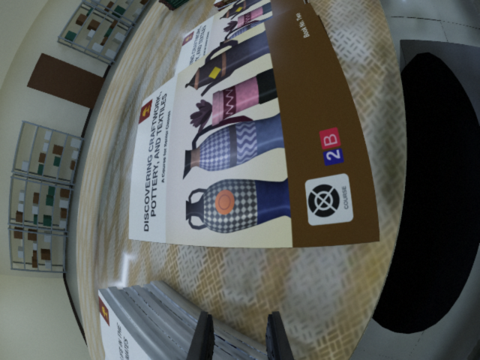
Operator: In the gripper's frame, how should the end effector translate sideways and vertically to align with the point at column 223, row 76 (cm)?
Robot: In the end effector's frame, pointing the fingers straight at the point at column 223, row 76 calls for a shift of 1.6 cm to the left and 16.8 cm up.
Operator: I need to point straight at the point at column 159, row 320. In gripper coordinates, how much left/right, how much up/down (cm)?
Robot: The alignment correction needed for the point at column 159, row 320 in the gripper's own frame is 10.0 cm to the left and 10.7 cm down.
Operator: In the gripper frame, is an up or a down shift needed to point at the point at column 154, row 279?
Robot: For pointing at the point at column 154, row 279, the required vertical shift in the tool frame is down.
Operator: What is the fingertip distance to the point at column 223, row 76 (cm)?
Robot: Distance from the fingertips to the point at column 223, row 76: 20.6 cm.
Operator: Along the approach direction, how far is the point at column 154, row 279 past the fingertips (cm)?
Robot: Measured along the approach axis, the fingertips are short of the point at column 154, row 279 by 21.9 cm.
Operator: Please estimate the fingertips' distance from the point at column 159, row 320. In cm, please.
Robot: The distance from the fingertips to the point at column 159, row 320 is 17.2 cm.
